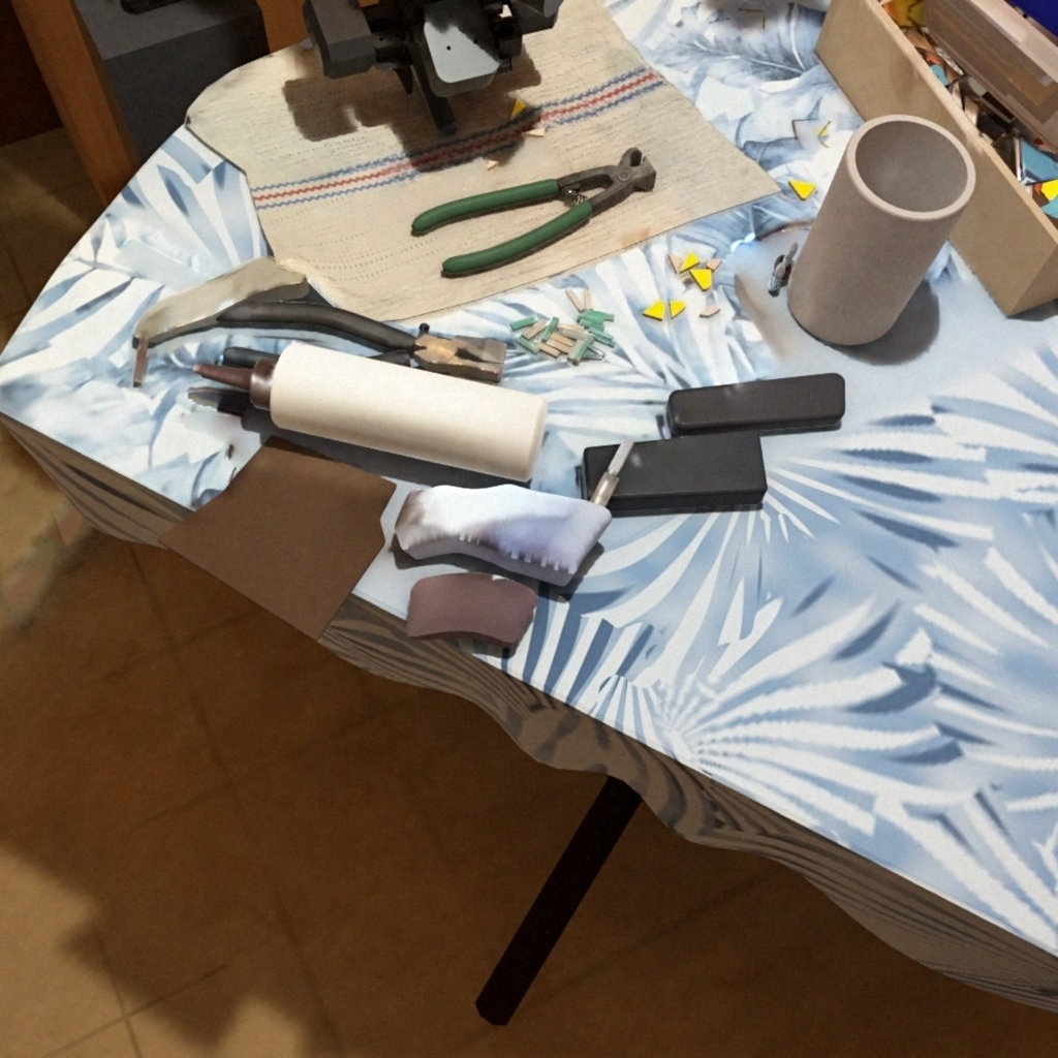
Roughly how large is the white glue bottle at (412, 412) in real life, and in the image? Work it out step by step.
Real span: about 18.4 cm
Endpoints: (272, 382), (542, 441)
Span in the image = sqrt((542 - 272)^2 + (441 - 382)^2) = 276 px
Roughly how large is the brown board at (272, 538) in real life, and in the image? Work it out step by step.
Real span: about 11.4 cm
Endpoints: (238, 593), (325, 455)
Span in the image = sqrt((325 - 238)^2 + (593 - 455)^2) = 163 px
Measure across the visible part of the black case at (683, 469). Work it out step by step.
Real span: about 5.0 cm
Endpoints: (680, 437), (687, 508)
Span in the image = sqrt((687 - 680)^2 + (508 - 437)^2) = 71 px
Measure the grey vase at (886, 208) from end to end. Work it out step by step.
Real span: about 16.5 cm
Endpoints: (811, 332), (937, 125)
Span in the image = sqrt((937 - 811)^2 + (332 - 125)^2) = 242 px
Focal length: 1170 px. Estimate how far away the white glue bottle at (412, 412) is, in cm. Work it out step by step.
Depth = focal length * real span / span in the image = 1170 * 18.4 / 276 = 78.0 cm
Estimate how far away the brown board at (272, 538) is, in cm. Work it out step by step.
Depth = focal length * real span / span in the image = 1170 * 11.4 / 163 = 81.8 cm
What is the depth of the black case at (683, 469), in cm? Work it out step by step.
Depth = focal length * real span / span in the image = 1170 * 5.0 / 71 = 82.4 cm
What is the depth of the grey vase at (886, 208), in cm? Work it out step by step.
Depth = focal length * real span / span in the image = 1170 * 16.5 / 242 = 79.8 cm
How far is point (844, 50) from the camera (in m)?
0.97
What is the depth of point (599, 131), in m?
0.96
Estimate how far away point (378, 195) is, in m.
0.92
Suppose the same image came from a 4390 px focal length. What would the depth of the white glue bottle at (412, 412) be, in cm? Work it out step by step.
Depth = focal length * real span / span in the image = 4390 * 18.4 / 276 = 292.7 cm
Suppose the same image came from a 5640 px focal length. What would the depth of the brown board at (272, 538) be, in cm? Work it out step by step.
Depth = focal length * real span / span in the image = 5640 * 11.4 / 163 = 394.5 cm
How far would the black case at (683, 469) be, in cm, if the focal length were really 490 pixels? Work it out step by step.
Depth = focal length * real span / span in the image = 490 * 5.0 / 71 = 34.5 cm
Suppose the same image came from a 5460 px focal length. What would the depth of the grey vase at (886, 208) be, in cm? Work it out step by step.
Depth = focal length * real span / span in the image = 5460 * 16.5 / 242 = 372.3 cm
